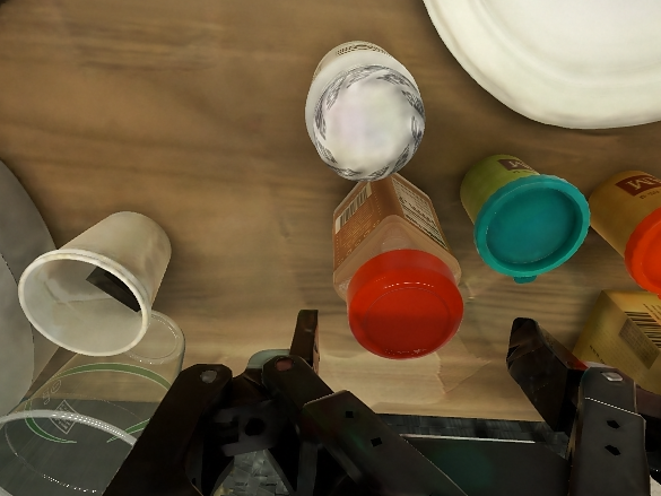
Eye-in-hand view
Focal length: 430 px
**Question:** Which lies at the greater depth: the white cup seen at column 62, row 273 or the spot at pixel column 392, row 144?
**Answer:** white cup seen at column 62, row 273

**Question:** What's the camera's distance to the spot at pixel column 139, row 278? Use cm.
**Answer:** 21.8

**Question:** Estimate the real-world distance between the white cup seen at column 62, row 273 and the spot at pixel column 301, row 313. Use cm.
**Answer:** 16.3

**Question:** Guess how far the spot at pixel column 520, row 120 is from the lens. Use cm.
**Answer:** 23.1

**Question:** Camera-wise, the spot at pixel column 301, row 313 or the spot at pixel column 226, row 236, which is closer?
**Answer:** spot at pixel column 301, row 313

